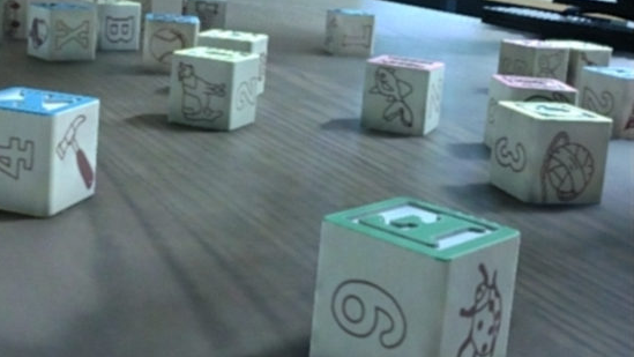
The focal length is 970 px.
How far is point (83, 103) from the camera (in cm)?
29.0
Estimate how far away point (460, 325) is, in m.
0.182
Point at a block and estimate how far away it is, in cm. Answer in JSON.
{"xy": [543, 163], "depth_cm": 33.1}
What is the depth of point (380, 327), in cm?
18.4
